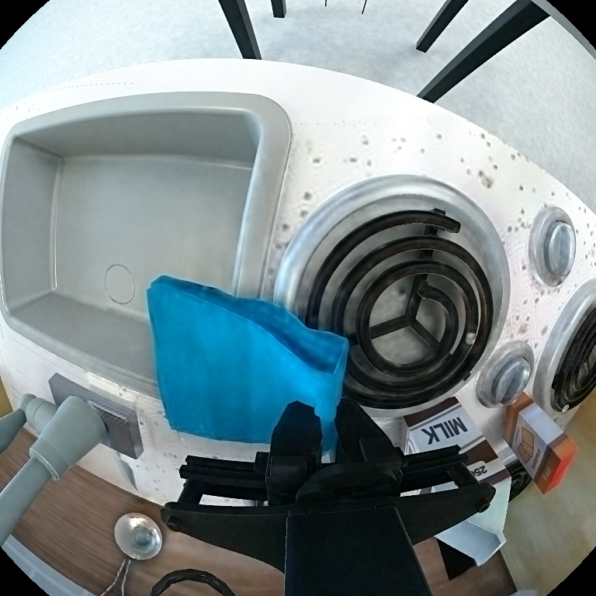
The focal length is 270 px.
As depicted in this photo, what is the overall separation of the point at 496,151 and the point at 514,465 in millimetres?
265

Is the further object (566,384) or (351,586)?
(566,384)

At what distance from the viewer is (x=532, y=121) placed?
0.551 meters

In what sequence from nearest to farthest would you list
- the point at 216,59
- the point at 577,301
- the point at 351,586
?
the point at 351,586
the point at 216,59
the point at 577,301

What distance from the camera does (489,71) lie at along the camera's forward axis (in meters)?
0.515

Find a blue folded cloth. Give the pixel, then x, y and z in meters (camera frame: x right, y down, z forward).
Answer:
[246,344], at (-0.023, 0.020, 0.115)

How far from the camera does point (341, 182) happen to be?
116mm

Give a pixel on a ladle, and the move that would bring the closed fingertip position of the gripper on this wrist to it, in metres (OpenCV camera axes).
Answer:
(141, 528), offset (-0.164, 0.168, 0.043)

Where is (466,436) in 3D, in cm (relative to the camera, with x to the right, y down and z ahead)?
(9.4, 7.7, 11.4)

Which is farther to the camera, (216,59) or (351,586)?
(216,59)

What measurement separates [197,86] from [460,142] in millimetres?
141

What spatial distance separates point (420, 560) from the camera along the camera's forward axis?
17.6 cm

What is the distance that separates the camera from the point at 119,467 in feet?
0.613

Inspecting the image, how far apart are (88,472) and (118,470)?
0.231ft

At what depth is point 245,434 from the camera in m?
0.150

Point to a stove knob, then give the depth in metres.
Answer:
(518, 374), 0.129 metres

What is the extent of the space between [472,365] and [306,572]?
0.130 metres

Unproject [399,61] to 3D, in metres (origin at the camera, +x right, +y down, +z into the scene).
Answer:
(0.308, -0.718, 0.545)

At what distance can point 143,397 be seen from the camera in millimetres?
156

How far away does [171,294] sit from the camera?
0.112 meters
